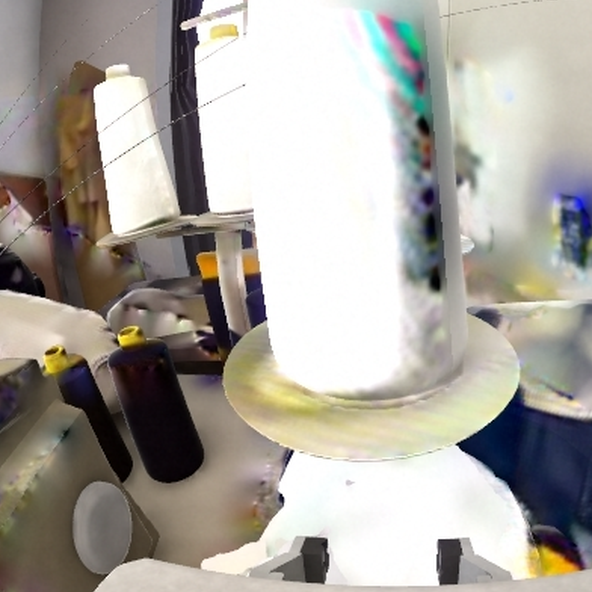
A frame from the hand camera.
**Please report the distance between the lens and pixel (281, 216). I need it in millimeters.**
128

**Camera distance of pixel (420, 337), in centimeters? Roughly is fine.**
13

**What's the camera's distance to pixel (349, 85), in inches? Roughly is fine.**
4

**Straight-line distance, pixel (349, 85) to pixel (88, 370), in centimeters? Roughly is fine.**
44

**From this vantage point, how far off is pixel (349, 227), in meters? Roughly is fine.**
0.12

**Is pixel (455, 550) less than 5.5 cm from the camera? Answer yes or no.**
no

